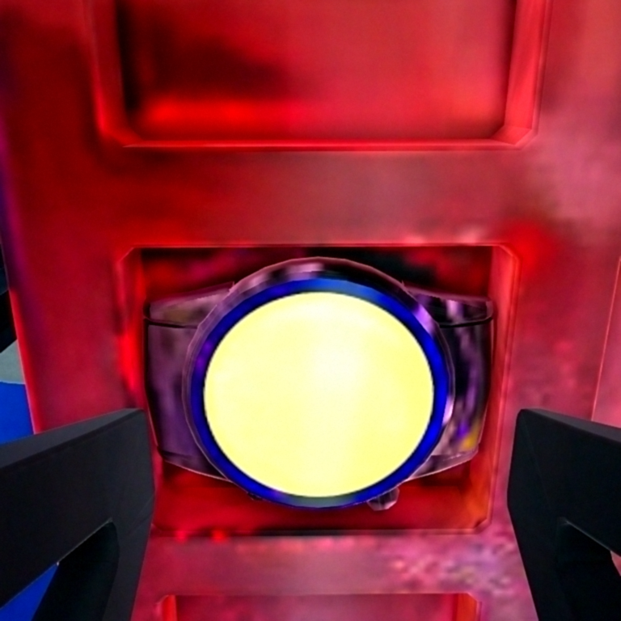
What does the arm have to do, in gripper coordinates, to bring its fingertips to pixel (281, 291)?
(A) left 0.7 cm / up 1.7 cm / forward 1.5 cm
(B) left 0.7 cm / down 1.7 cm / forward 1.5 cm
A
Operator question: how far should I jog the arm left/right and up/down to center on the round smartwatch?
left 0.2 cm / up 0.5 cm
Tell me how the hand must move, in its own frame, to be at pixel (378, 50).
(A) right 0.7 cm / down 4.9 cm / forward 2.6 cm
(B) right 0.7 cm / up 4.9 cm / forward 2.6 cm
B
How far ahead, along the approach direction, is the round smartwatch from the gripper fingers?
1.5 cm
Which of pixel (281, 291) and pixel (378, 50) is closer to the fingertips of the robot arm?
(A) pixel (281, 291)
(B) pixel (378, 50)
A
